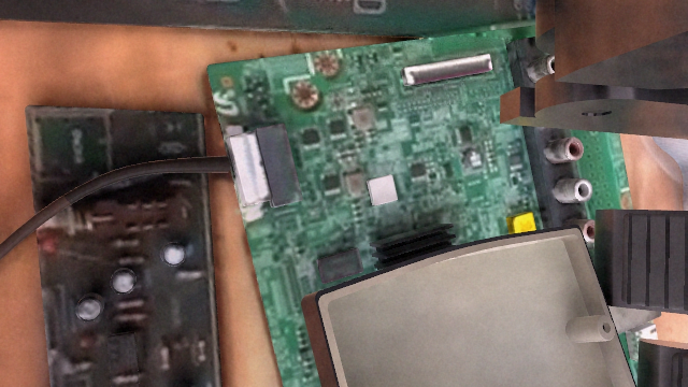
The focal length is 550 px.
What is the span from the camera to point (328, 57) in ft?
0.594

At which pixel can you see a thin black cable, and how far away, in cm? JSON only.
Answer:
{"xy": [175, 165], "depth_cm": 15.4}

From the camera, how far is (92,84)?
0.161 meters

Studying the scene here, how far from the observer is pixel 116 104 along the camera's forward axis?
163mm

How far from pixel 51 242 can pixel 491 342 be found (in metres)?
0.118

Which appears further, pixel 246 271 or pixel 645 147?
pixel 645 147

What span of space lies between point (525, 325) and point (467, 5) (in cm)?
12.9

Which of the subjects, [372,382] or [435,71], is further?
[435,71]

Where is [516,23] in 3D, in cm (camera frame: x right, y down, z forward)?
(6.7, -6.6, 21.3)

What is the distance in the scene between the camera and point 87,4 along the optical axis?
15.7 cm

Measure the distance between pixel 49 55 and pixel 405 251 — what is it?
121mm

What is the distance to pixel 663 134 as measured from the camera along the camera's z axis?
0.069 meters

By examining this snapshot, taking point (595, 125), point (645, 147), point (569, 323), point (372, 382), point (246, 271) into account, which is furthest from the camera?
point (645, 147)

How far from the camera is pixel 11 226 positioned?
0.151 m

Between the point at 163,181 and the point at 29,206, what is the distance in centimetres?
3.6

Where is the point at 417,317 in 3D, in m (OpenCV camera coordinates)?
(0.015, 0.026, 0.114)

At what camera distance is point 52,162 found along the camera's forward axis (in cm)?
15.2

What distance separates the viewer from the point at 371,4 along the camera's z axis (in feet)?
0.625
